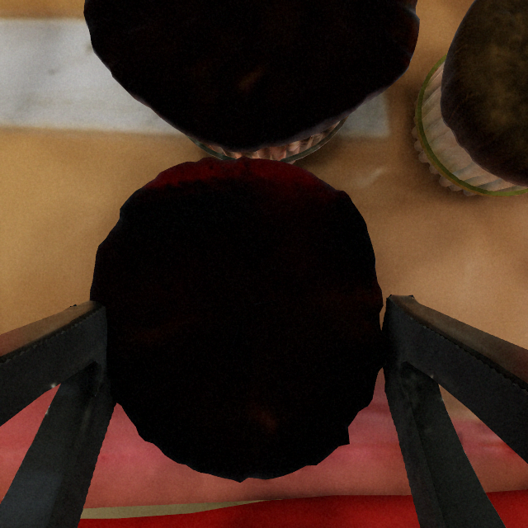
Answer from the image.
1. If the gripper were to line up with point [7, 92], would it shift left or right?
Left
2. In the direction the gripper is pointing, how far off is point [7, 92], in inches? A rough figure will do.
Approx. 3 in
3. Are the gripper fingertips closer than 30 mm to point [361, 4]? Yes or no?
No
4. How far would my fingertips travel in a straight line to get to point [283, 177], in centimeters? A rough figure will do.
Approx. 3 cm
